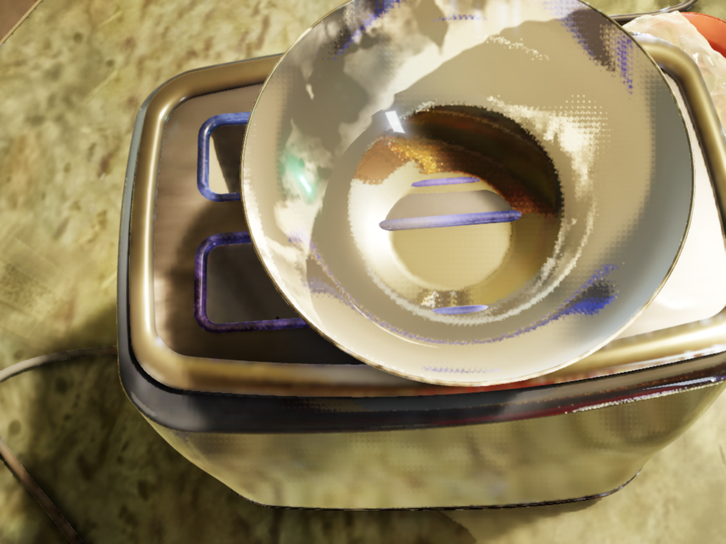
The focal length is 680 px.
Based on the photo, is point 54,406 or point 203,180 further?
point 54,406

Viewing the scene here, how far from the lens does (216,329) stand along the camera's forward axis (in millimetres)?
228

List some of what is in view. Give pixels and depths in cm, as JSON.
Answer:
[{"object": "metal bowl", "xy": [330, 144], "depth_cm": 22.7}]

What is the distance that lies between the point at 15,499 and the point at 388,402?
0.938ft

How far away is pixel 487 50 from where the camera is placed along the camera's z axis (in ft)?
0.726

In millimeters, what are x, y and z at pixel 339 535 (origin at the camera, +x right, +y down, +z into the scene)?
(-13, 145, 376)

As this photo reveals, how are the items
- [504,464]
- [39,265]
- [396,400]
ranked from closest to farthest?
[396,400], [504,464], [39,265]

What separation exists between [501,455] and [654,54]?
6.20 inches

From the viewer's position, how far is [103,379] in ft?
1.357

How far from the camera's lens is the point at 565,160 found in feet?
0.743

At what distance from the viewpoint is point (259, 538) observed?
0.377 meters

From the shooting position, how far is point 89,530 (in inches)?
15.13

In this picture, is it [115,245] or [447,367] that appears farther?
[115,245]

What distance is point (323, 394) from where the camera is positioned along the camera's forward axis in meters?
0.216

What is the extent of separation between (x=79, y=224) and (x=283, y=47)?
18.7 centimetres

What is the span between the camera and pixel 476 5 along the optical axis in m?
0.209

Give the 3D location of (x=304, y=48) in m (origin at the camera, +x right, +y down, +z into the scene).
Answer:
(-0.017, -0.065, 0.199)

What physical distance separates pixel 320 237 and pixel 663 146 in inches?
4.17
